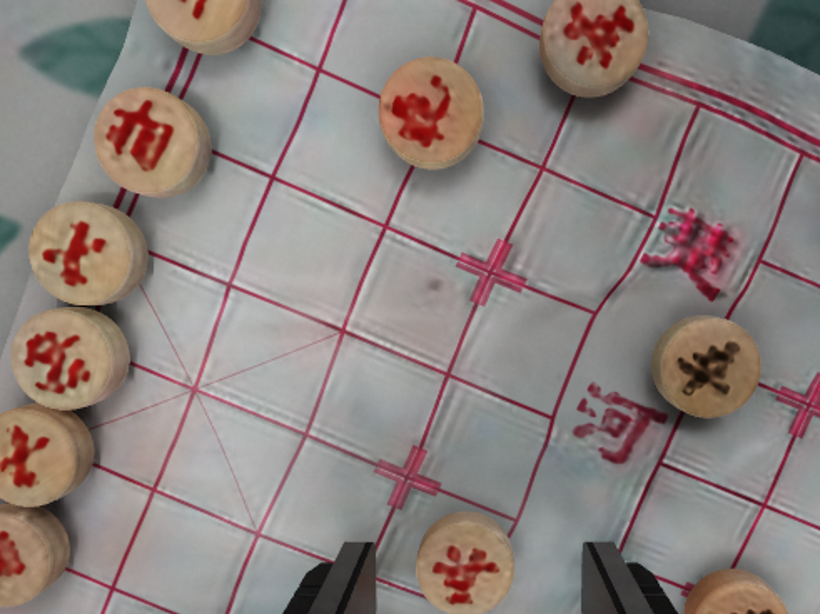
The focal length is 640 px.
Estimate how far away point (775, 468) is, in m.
0.169
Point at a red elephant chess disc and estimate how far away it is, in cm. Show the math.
Position in the image: (142, 152)
Opposite edges: (129, 190), (175, 97)
Span in the image = √((175 − 129)² + (190 − 97)²) = 104 px
True span ≈ 2.4 cm
Depth = focal length × true span ÷ span in the image = 640 × 2.4 ÷ 104 = 14.8 cm
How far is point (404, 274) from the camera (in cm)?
16.2
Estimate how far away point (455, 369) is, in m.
0.165
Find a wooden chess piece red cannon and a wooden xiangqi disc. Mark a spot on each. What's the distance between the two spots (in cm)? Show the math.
Wooden chess piece red cannon: pixel (421, 115), depth ≈ 14.9 cm
Wooden xiangqi disc: pixel (17, 454), depth ≈ 15.6 cm
Offset across the image ≈ 12.7 cm
Depth offset = 15.6 − 14.9 = 0.7 cm
Total distance = √(offset across the image² + depth offset²) = √(12.7² + 0.7²) = 12.7 cm
